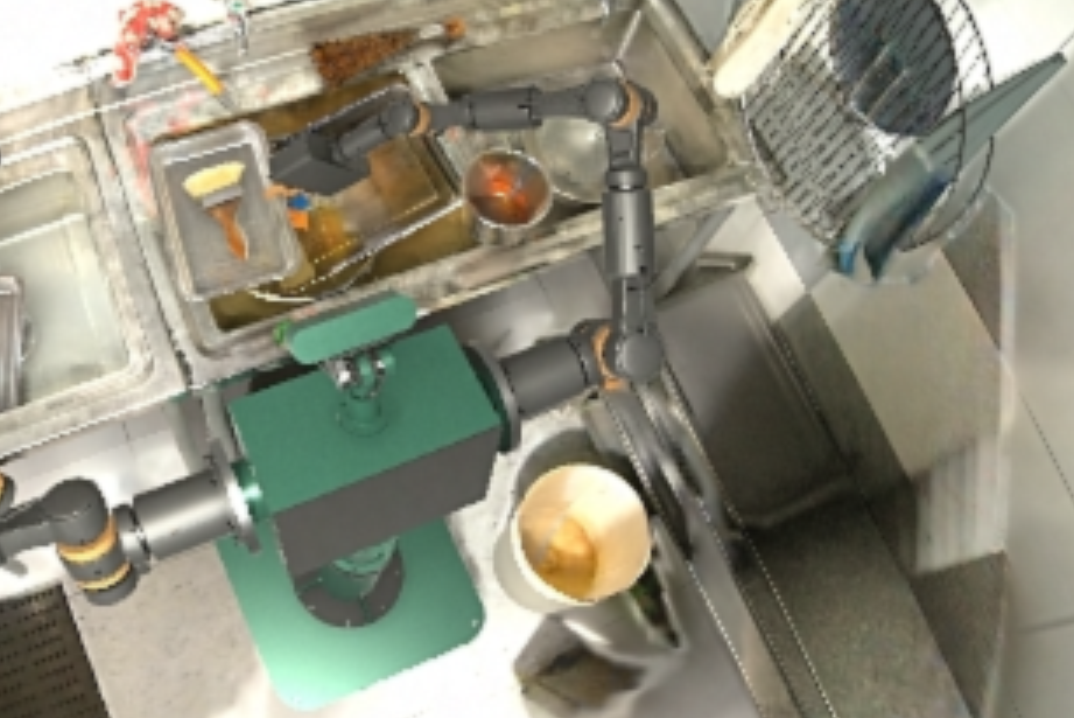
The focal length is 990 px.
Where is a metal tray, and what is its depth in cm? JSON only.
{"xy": [267, 246], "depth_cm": 156.4}
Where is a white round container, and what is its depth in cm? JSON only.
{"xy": [599, 537], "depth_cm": 245.0}
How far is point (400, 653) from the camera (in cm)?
208.0
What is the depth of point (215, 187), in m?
1.58
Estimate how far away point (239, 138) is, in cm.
162.3
